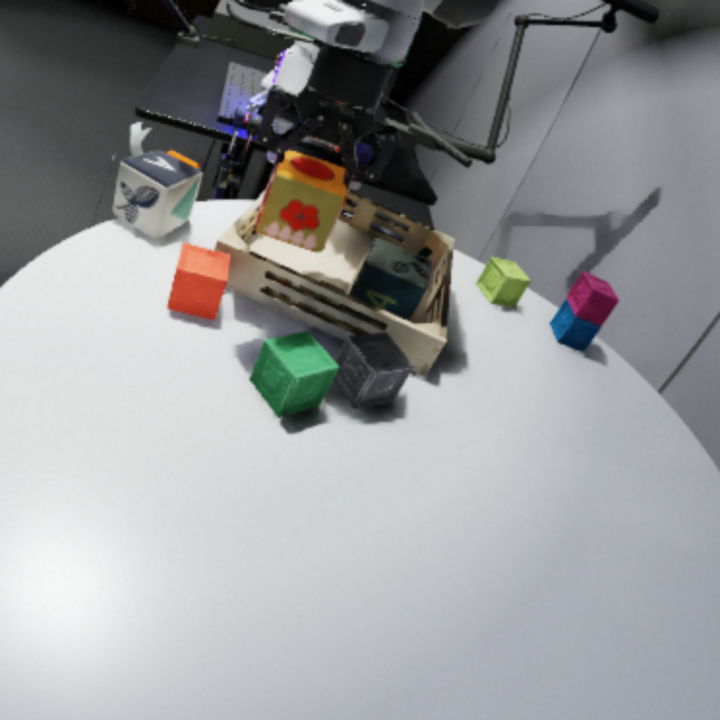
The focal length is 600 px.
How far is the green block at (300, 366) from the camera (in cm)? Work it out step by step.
Physical size ≈ 7.4 cm
Endpoints: (261, 395), (323, 349)
Apparent size = √((323 - 261)² + (395 - 349)²) = 77 px
Distance from the camera = focal length · physical size / apparent size = 600 · 7.4 / 77 = 57.7 cm
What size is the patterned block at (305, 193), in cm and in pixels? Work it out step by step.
Physical size ≈ 10.2 cm
Endpoints: (289, 243), (318, 158)
Apparent size = √((318 - 289)² + (243 - 158)²) = 90 px
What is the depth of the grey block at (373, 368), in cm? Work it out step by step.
Physical size ≈ 7.3 cm
Endpoints: (371, 334), (377, 404)
Apparent size = √((377 - 371)² + (404 - 334)²) = 70 px
Distance from the camera = focal length · physical size / apparent size = 600 · 7.3 / 70 = 62.6 cm
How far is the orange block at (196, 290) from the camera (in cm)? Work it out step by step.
Physical size ≈ 7.3 cm
Endpoints: (191, 315), (207, 250)
Apparent size = √((207 - 191)² + (315 - 250)²) = 67 px
Distance from the camera = focal length · physical size / apparent size = 600 · 7.3 / 67 = 65.4 cm
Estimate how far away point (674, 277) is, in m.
1.12
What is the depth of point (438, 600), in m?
0.44
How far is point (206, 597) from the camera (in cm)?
37.8
